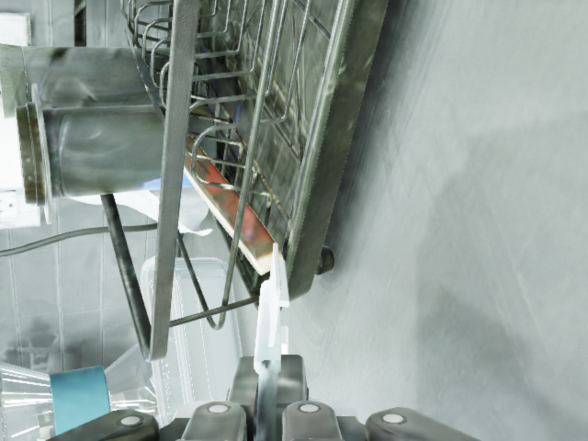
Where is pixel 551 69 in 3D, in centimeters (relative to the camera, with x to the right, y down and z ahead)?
(9.7, -5.7, 24.7)

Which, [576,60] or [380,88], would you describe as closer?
[576,60]

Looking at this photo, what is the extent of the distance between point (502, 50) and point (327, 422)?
190 mm

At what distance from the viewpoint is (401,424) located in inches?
5.41

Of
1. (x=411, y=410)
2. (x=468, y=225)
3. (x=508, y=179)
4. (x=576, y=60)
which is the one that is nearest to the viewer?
(x=411, y=410)

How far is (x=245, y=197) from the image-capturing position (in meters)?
0.330

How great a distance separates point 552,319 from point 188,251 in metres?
0.547

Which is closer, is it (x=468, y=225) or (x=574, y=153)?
(x=574, y=153)

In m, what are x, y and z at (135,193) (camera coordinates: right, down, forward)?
(-0.139, -0.024, 0.576)

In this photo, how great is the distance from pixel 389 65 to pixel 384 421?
24.4cm

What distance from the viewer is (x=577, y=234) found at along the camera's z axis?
0.799 ft

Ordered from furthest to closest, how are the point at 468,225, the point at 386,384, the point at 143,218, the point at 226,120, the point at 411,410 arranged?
the point at 143,218, the point at 226,120, the point at 386,384, the point at 468,225, the point at 411,410

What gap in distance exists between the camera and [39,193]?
0.436m

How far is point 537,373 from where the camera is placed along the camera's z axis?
26.9 centimetres

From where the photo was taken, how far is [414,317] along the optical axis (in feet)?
1.138

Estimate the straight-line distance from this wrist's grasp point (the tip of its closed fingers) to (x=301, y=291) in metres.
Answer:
0.214

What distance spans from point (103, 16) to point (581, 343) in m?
0.507

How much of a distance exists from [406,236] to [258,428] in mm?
199

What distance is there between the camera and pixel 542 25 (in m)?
0.250

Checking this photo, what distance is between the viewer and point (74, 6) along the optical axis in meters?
0.529

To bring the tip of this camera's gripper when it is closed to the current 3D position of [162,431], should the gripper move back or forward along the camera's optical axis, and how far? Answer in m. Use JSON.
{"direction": "back", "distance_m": 0.045}

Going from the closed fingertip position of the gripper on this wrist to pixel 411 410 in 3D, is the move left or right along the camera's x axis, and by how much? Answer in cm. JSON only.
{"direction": "right", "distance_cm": 3.3}

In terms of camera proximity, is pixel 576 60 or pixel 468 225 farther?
pixel 468 225

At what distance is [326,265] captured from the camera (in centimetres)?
41.8

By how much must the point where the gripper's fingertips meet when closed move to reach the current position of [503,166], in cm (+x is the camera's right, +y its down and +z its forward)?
(9.5, -7.3, 8.3)

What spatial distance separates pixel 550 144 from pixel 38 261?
0.618m

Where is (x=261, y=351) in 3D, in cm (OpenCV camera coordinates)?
(-0.9, 3.7, 18.3)
